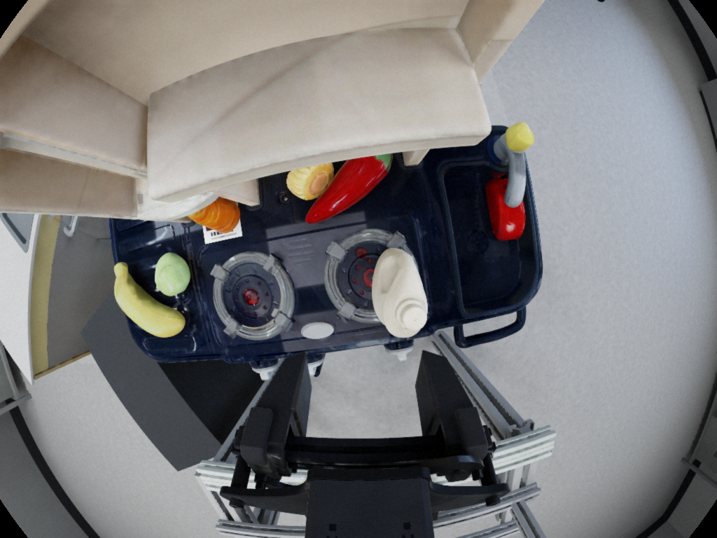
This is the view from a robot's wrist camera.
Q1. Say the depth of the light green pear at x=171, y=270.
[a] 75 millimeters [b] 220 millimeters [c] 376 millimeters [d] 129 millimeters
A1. [b]

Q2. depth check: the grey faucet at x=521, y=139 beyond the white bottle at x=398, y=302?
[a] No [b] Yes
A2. [b]

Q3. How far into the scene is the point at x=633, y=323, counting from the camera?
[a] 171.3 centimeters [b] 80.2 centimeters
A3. [b]

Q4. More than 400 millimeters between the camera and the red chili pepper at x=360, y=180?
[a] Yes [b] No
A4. [b]

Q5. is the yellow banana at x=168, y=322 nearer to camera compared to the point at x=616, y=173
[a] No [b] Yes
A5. [b]

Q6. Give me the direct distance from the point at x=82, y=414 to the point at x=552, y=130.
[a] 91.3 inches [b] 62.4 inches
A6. [a]

